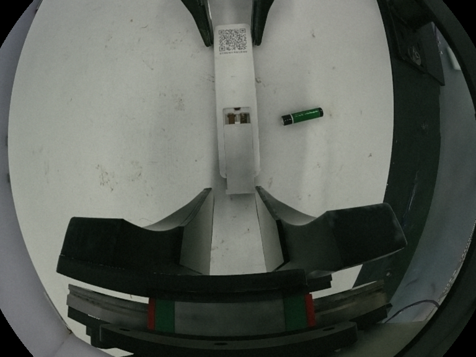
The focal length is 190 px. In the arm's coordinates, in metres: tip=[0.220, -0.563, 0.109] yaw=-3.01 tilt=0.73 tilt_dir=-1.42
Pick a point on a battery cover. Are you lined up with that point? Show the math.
Battery cover: pixel (240, 160)
Where the gripper would land, going straight down: (233, 181)
Offset right in the image ≈ 0.007 m
Offset up in the image ≈ 0.017 m
Image right, in the arm's axes = (cos(yaw), sin(yaw)) = (cos(-3.01), sin(-3.01)) = (-0.991, -0.131)
Image up, in the arm's axes = (-sin(yaw), cos(yaw)) = (0.131, -0.991)
Move = offset right · image right + offset up · image up = 0.007 · (-0.991, -0.131) + 0.017 · (0.131, -0.991) = (-0.005, -0.018) m
New position = tip + move = (0.220, -0.563) + (-0.005, -0.018) = (0.215, -0.581) m
Length of the move = √((-0.005)² + (-0.018)²) = 0.019 m
Lined up (within 0.02 m)? 0.019 < 0.02, so yes
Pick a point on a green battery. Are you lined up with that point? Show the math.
Green battery: pixel (285, 118)
Where the gripper would land, going straight down: (233, 181)
Offset right in the image ≈ 0.051 m
Offset up in the image ≈ 0.054 m
Image right, in the arm's axes = (cos(yaw), sin(yaw)) = (cos(-3.01), sin(-3.01)) = (-0.991, -0.131)
Image up, in the arm's axes = (-sin(yaw), cos(yaw)) = (0.131, -0.991)
Move = offset right · image right + offset up · image up = 0.051 · (-0.991, -0.131) + 0.054 · (0.131, -0.991) = (-0.043, -0.060) m
New position = tip + move = (0.220, -0.563) + (-0.043, -0.060) = (0.177, -0.623) m
Length of the move = √((-0.043)² + (-0.060)²) = 0.074 m
Lined up (within 0.02 m)? 0.074 ≥ 0.02, so no
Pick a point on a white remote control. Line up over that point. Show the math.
White remote control: pixel (242, 84)
Where the gripper would land, going straight down: (233, 181)
Offset right in the image ≈ 0.012 m
Offset up in the image ≈ 0.084 m
Image right, in the arm's axes = (cos(yaw), sin(yaw)) = (cos(-3.01), sin(-3.01)) = (-0.991, -0.131)
Image up, in the arm's axes = (-sin(yaw), cos(yaw)) = (0.131, -0.991)
Move = offset right · image right + offset up · image up = 0.012 · (-0.991, -0.131) + 0.084 · (0.131, -0.991) = (-0.001, -0.085) m
New position = tip + move = (0.220, -0.563) + (-0.001, -0.085) = (0.219, -0.648) m
Length of the move = √((-0.001)² + (-0.085)²) = 0.085 m
Lined up before moving (within 0.02 m)? 0.085 ≥ 0.02, so no
